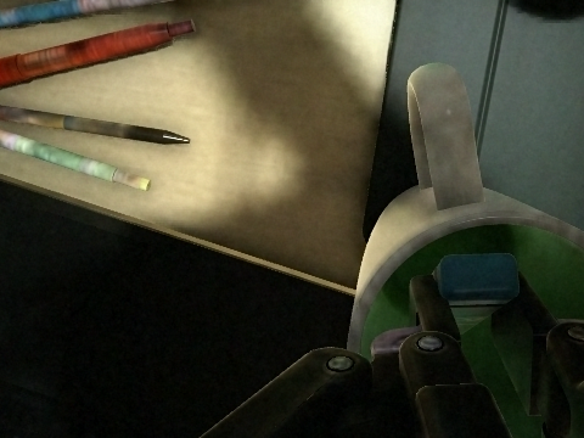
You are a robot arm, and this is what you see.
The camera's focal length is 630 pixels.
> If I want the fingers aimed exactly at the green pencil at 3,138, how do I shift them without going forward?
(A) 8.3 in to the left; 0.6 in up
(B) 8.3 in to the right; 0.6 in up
A
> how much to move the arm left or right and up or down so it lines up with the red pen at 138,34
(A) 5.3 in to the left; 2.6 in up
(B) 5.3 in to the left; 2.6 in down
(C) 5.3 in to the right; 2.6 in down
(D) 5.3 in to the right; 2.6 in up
A
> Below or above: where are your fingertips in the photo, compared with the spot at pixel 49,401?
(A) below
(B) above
B
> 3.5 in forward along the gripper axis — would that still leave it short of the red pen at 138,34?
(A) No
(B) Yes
B
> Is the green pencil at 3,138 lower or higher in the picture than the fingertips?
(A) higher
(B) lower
A
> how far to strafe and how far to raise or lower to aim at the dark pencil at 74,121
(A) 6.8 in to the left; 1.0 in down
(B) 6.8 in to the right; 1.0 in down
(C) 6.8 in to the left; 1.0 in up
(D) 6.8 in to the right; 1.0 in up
C
